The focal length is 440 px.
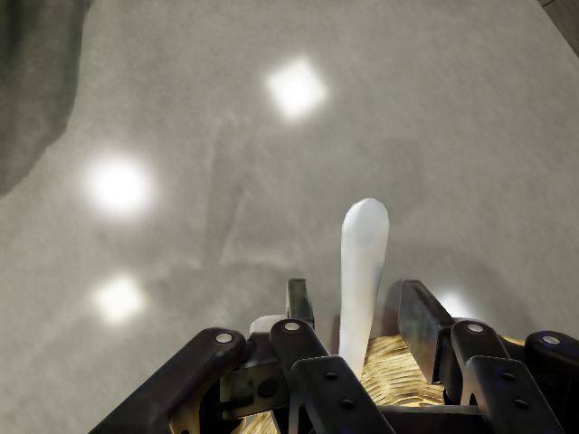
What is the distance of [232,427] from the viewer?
0.372 ft

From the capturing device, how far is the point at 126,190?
0.770 feet

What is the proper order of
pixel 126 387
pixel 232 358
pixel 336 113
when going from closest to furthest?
pixel 232 358 < pixel 126 387 < pixel 336 113

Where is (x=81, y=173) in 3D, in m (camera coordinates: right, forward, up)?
(-0.111, 0.235, 0.024)

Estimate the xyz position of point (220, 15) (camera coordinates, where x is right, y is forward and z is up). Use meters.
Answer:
(-0.040, 0.252, 0.116)

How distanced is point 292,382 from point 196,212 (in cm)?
15.1

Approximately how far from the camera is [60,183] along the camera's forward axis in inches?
9.18

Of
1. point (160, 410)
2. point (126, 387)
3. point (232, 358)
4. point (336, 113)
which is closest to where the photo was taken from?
point (160, 410)

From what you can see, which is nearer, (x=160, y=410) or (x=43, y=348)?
(x=160, y=410)

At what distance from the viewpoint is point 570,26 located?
1.292 metres

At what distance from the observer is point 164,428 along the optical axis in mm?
80

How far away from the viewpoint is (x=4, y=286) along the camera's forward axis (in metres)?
0.224

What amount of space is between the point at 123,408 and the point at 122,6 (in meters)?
0.236

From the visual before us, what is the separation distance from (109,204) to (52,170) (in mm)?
36

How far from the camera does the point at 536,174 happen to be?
249mm

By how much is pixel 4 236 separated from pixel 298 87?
0.578ft

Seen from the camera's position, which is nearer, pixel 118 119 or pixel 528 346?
pixel 528 346

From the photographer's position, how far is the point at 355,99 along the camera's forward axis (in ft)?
0.819

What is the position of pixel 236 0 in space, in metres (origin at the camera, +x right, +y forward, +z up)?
(-0.031, 0.254, 0.126)

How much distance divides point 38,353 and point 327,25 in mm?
236

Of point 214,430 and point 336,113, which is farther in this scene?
point 336,113

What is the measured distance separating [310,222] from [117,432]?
6.63 inches

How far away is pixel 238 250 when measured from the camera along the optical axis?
233 millimetres
